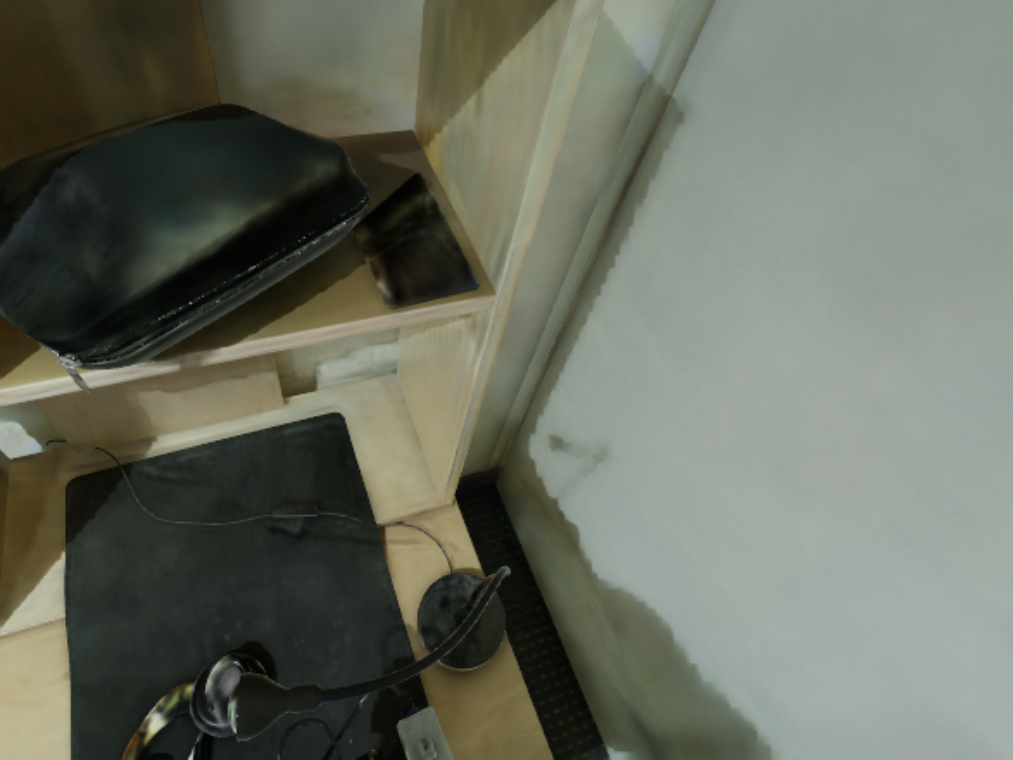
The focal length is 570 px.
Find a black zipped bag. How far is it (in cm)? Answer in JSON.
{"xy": [125, 247], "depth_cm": 34.2}
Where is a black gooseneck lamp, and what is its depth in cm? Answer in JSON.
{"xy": [454, 641], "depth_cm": 38.8}
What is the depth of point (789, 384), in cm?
66.7
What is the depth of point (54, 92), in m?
0.466
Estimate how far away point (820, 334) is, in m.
0.617
